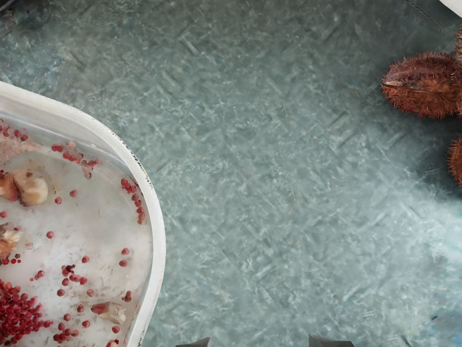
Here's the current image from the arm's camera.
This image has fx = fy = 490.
[request] Am I, at my fingertips, closer than 8 centimeters to the pod flake seen at column 8, row 240? Yes or no?
[reply] no
[request] How far to the side of the end effector does the dried plant fragment seen at column 19, row 191 lie? Answer in cm. A rough figure will do.
[reply] left 15 centimeters
[request] aligned with pixel column 374, row 218 within 4 centimeters? Yes or no?
[reply] no
[request] How should I move — left/right, up/down — so the gripper aims at pixel column 277, row 108? Answer in cm. A rough figure will do.
[reply] right 2 centimeters, up 12 centimeters
